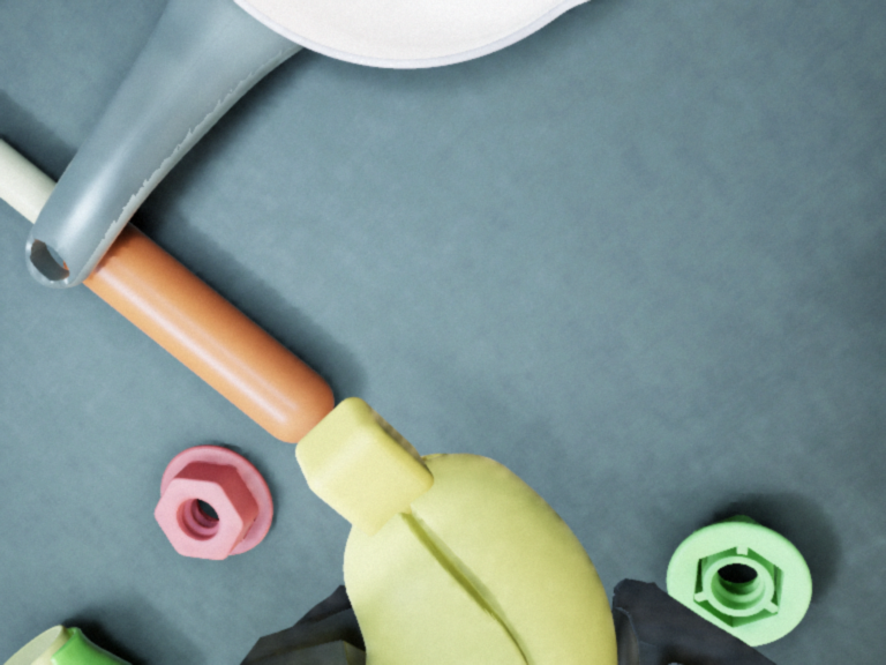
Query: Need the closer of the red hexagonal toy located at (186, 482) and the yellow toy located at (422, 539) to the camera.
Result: The yellow toy
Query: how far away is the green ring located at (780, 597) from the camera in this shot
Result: 10 inches
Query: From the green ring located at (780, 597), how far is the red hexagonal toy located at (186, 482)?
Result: 6 inches
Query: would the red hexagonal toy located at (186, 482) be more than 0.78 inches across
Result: Yes
